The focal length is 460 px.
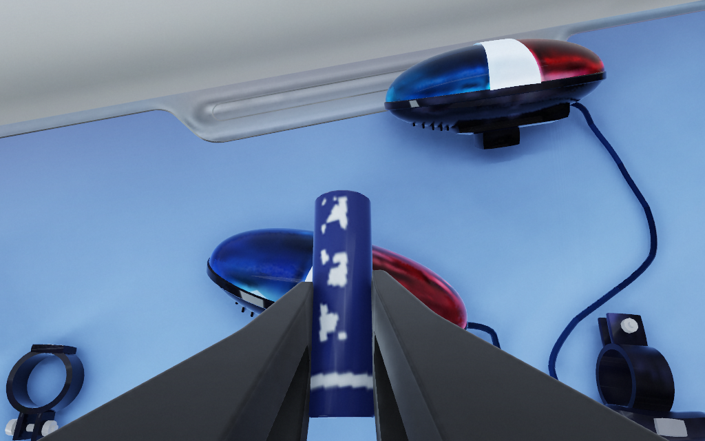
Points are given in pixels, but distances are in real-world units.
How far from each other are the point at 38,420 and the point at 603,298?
0.820 feet

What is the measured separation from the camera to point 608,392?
200mm

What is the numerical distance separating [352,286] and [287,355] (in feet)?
0.106

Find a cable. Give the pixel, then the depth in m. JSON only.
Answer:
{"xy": [598, 304], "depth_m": 0.214}

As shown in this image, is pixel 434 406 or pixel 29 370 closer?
pixel 434 406

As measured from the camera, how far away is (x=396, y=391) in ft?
0.192

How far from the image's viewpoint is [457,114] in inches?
8.37

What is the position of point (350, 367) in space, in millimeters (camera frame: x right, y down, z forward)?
(0, 29, 91)

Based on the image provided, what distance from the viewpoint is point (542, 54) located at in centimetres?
20.7

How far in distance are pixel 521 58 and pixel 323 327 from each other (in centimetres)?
16.6

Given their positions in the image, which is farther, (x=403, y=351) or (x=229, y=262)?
(x=229, y=262)

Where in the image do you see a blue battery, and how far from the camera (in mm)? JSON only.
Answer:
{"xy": [341, 303], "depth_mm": 96}

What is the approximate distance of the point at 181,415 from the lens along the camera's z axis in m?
0.043

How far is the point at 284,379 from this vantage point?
66mm

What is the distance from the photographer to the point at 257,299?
17.0cm

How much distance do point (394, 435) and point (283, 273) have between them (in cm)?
9.8

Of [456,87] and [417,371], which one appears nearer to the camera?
[417,371]

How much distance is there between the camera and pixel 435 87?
208mm

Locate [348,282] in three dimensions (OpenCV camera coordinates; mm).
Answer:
(-1, 13, 98)
